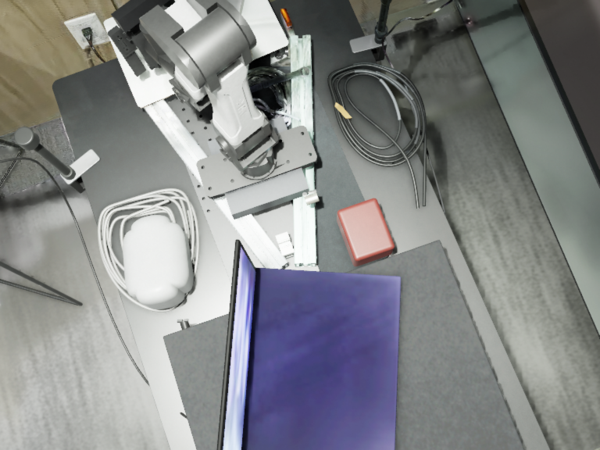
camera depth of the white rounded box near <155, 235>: 1.18 m.
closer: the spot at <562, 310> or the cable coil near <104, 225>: The cable coil near <104, 225>.
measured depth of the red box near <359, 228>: 1.19 m.
